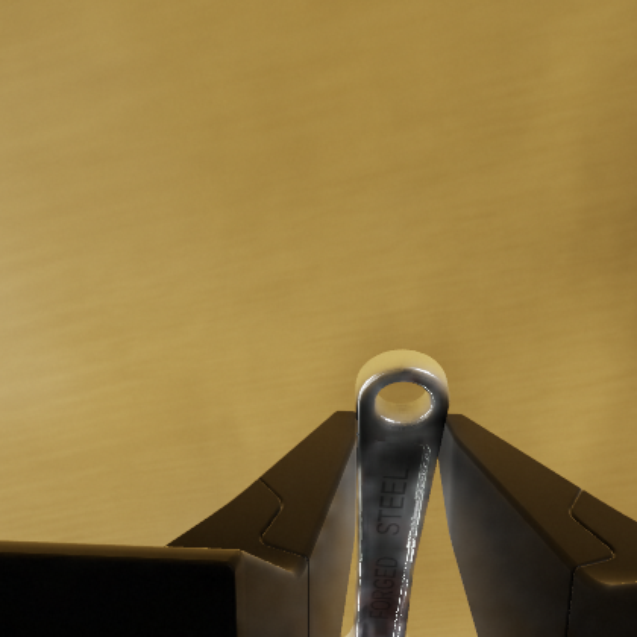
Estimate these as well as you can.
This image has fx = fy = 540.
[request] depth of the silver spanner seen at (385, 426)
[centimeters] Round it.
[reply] ~10 cm
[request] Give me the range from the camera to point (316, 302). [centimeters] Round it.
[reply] ~13 cm
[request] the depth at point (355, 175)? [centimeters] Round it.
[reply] ~11 cm
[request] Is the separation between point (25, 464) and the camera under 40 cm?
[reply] Yes
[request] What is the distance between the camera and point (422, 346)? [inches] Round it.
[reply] ~5 in
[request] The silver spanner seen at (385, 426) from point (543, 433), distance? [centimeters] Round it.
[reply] ~7 cm
